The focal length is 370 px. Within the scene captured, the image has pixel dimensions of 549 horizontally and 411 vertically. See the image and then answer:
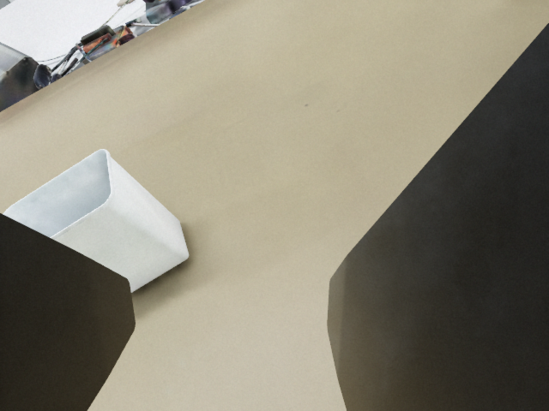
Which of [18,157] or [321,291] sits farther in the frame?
[18,157]

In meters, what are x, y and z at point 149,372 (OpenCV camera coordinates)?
(-0.087, 0.116, 0.255)

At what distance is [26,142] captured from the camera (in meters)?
0.53

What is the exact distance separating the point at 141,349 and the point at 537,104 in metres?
0.29

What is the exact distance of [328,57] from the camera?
36.7 cm

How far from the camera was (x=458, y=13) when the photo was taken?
33.1cm

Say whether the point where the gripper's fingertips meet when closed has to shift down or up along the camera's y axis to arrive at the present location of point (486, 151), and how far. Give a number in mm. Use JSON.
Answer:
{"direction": "up", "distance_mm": 23}

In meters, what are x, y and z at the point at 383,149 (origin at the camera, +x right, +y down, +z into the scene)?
(0.084, -0.043, 0.282)

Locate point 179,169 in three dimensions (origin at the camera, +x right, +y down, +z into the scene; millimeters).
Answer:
(-94, -36, 362)

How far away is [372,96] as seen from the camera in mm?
317

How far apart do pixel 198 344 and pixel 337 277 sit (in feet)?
0.71

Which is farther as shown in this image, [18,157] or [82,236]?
[18,157]

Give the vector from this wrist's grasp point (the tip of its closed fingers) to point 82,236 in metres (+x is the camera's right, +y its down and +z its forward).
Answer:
(-0.112, 0.000, 0.157)

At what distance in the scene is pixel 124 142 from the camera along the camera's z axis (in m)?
0.43

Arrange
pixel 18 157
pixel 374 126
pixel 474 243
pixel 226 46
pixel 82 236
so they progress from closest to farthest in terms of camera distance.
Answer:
pixel 474 243 < pixel 82 236 < pixel 374 126 < pixel 226 46 < pixel 18 157

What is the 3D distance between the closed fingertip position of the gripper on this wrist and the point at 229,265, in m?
0.21

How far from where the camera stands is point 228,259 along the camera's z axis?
0.926 ft

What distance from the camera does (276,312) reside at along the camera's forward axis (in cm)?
24.4

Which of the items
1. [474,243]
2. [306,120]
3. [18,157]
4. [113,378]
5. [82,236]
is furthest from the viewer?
[18,157]

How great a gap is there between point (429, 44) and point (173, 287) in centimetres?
30.1

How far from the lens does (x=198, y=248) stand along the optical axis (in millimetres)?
300

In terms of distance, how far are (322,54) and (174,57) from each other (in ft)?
0.73

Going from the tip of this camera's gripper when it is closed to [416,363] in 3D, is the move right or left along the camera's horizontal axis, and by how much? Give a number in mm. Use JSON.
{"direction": "right", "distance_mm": 21}

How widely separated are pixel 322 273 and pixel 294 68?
0.751 feet

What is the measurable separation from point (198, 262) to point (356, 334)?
0.25 m

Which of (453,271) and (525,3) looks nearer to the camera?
(453,271)

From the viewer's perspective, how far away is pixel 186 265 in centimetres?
29.6
